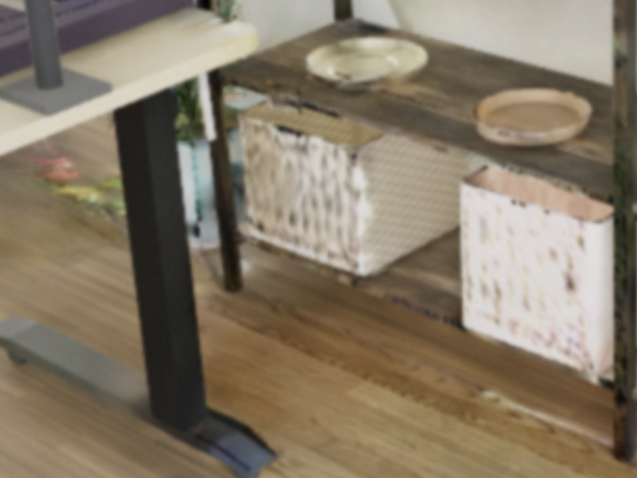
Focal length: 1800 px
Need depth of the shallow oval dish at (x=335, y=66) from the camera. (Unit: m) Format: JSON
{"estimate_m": 3.02}
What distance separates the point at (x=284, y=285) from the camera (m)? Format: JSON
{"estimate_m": 3.25}
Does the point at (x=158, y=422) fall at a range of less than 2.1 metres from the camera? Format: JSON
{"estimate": false}
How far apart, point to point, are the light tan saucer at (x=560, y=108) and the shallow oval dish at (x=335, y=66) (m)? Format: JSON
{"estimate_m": 0.43}
